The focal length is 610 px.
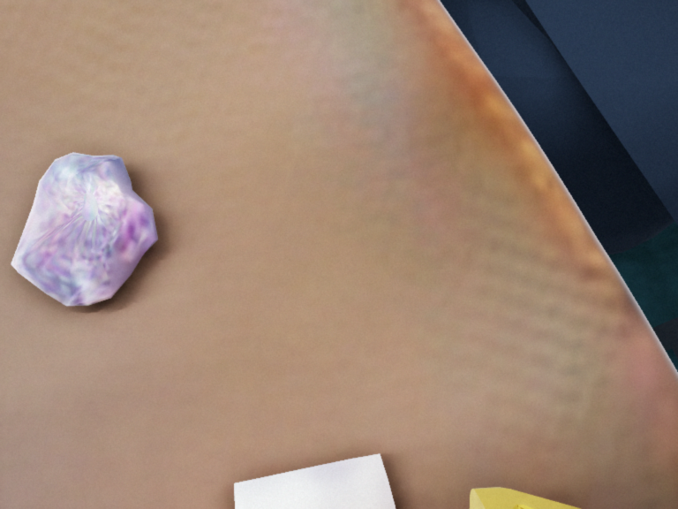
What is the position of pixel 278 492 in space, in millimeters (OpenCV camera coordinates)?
(-11, 43, 109)

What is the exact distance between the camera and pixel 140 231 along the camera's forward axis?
12.3cm

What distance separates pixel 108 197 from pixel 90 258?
0.51 inches

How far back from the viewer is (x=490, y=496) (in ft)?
0.271

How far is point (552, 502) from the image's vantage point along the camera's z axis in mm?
79

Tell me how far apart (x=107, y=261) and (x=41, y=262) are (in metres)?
0.013

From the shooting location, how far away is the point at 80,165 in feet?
0.423

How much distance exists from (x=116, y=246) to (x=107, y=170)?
16 mm

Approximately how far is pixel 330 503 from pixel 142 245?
0.062 metres

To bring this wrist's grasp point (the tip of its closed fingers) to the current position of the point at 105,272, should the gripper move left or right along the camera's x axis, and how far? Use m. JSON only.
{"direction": "left", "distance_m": 0.046}

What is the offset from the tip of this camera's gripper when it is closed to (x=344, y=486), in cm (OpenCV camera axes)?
(0.1, 0.2, 2.0)

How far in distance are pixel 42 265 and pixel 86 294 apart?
0.011 metres

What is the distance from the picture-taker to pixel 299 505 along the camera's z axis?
4.26 inches

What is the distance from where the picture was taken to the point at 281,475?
11.0 cm

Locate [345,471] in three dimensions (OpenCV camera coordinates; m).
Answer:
(0.001, 0.039, 0.110)

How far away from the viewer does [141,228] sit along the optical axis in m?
0.123

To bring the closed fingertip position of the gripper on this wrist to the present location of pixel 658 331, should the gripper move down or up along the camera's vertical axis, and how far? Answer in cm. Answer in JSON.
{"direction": "down", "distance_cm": 7.2}

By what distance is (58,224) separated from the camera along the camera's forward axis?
123mm

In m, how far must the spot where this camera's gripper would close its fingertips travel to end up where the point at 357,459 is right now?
0.021

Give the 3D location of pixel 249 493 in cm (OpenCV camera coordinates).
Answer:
(-1.6, 4.3, 10.9)

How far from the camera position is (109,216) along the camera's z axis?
0.121 meters
